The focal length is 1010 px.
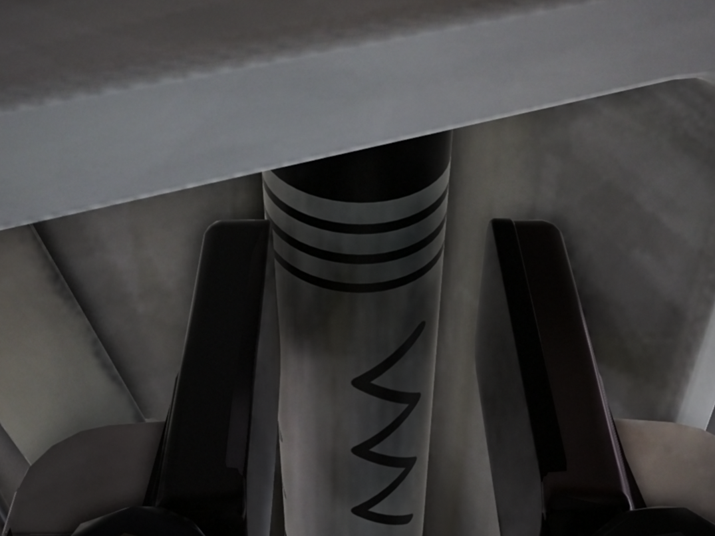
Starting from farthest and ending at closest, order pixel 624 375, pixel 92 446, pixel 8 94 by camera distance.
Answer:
pixel 624 375
pixel 92 446
pixel 8 94

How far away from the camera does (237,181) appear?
4.61 inches

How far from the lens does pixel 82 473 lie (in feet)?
0.27

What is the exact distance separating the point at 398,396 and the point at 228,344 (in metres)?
0.04

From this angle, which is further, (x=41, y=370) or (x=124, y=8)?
(x=41, y=370)

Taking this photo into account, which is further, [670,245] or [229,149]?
[670,245]

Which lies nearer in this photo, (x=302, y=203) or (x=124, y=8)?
(x=124, y=8)

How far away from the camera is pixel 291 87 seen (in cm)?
6.0

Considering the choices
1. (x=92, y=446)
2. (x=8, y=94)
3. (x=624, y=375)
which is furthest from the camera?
(x=624, y=375)

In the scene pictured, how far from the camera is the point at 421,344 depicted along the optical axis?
0.12 meters

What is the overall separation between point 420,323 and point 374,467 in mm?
23

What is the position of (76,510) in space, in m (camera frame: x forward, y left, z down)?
(0.080, 0.022, 0.019)

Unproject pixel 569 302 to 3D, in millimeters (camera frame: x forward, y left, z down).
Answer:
(94, -20, 3)

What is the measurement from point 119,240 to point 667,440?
0.06 metres

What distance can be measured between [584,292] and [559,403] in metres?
0.03

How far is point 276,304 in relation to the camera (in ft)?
0.36

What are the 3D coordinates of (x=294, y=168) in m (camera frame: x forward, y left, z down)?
(0.101, 0.006, -0.010)

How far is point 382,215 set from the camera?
0.10 meters

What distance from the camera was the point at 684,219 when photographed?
0.303 feet

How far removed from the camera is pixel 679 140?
9.0cm

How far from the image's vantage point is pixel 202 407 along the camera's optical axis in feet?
0.27
